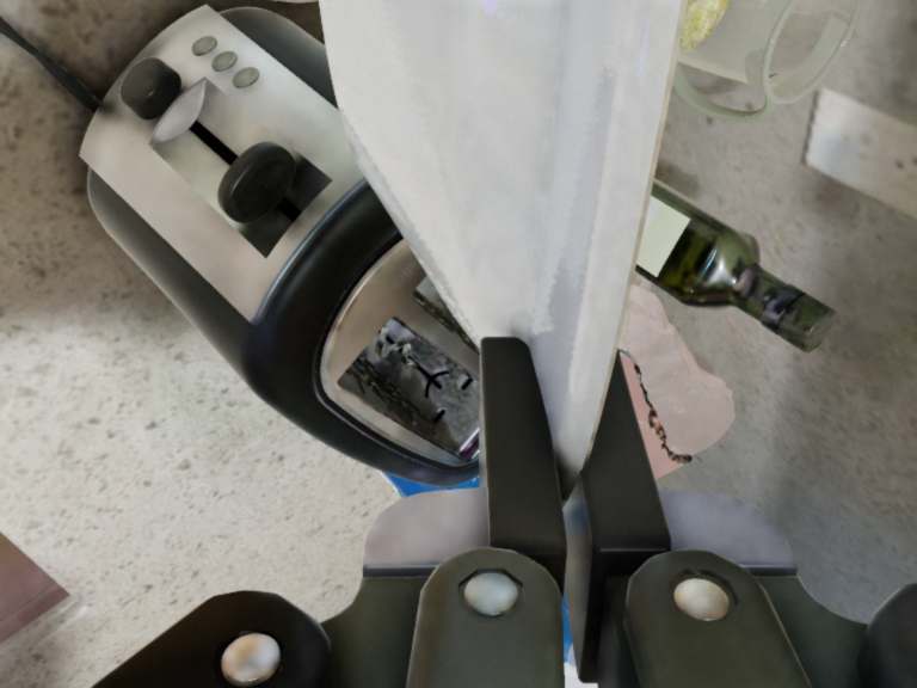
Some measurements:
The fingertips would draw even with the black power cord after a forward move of 0.331 meters.
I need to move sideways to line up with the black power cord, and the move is 0.204 meters to the left.
